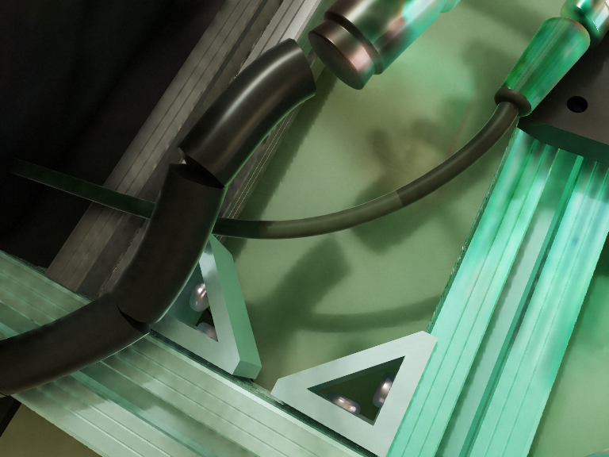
Comparing the point at [507, 210] and the thick black cord @ [270, 88], the more distant object is the point at [507, 210].
The thin cord @ [514, 101] and the point at [381, 222] are 75 mm apart.
Of the point at [575, 282] and the point at [381, 222], the more distant from the viewpoint is the point at [381, 222].
As far as I can tell, the point at [277, 193] is 211 mm from the camera.
